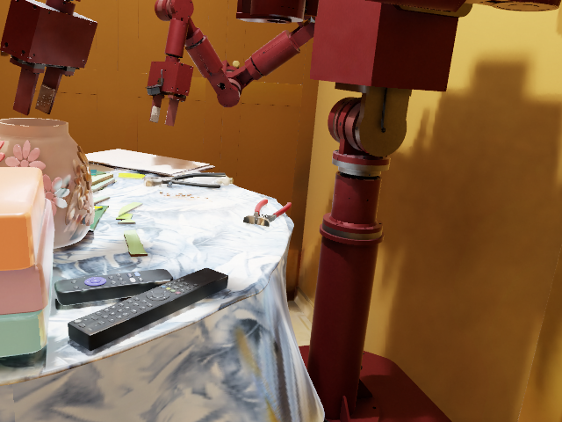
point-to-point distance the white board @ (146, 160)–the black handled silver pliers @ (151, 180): 264mm
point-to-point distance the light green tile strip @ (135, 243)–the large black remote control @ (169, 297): 236mm
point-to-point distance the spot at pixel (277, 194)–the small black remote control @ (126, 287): 1602mm
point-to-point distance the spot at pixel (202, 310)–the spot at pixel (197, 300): 22mm
